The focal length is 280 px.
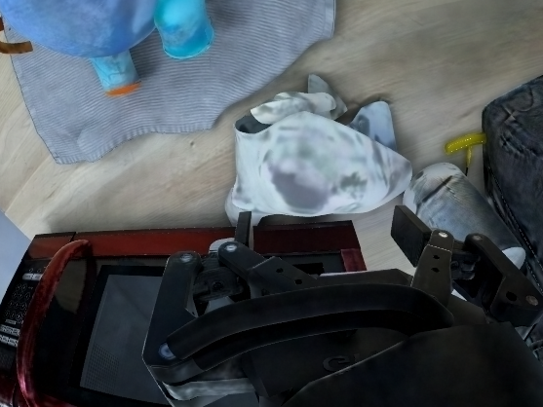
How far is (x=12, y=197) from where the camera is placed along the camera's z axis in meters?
0.320

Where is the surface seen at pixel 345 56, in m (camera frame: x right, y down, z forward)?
(0.070, -0.142, 0.238)

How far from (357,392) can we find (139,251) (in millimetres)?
318

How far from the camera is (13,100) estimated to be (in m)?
0.230

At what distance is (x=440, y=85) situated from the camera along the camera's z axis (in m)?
0.251

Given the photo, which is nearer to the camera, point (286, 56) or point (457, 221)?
point (286, 56)

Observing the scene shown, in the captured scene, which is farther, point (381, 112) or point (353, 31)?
point (381, 112)

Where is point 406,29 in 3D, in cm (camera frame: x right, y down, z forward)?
(13.0, -17.3, 21.6)

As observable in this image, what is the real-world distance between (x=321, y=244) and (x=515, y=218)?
0.238 metres

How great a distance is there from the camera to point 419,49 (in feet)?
0.747

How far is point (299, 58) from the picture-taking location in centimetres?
24.0

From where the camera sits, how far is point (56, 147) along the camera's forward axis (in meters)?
0.276

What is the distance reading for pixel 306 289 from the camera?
4.5 cm

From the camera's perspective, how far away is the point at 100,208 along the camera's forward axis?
0.345 metres

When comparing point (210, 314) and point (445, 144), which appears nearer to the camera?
point (210, 314)

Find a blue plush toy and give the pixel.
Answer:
[72,4]

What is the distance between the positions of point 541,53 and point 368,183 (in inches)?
12.50

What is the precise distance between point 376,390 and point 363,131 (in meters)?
0.258
